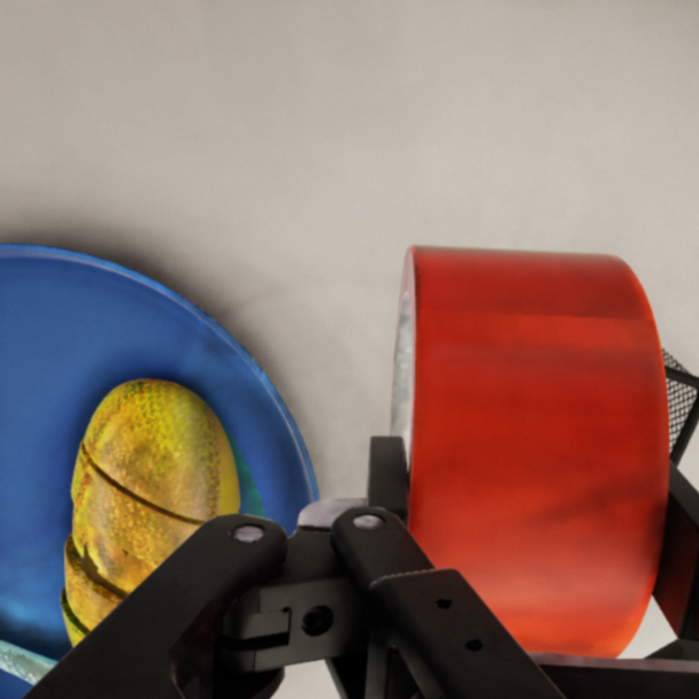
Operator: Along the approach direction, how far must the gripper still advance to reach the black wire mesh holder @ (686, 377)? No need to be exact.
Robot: 4 in.
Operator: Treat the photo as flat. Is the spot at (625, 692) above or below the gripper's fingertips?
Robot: Below.
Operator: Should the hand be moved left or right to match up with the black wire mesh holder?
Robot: Right.
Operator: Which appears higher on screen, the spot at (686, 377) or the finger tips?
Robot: The spot at (686, 377).
